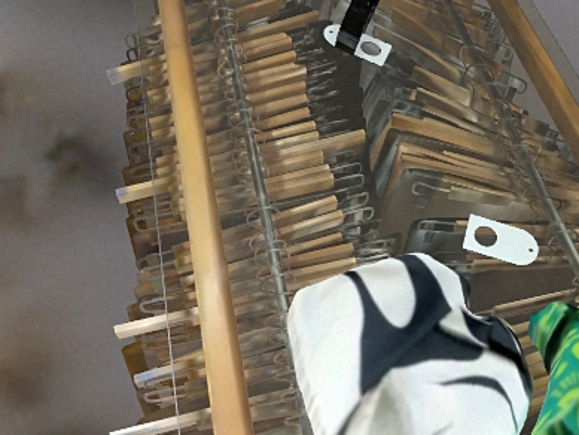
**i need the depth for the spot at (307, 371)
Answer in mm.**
589

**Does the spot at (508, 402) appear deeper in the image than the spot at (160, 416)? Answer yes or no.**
No.

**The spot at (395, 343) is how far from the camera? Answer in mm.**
573

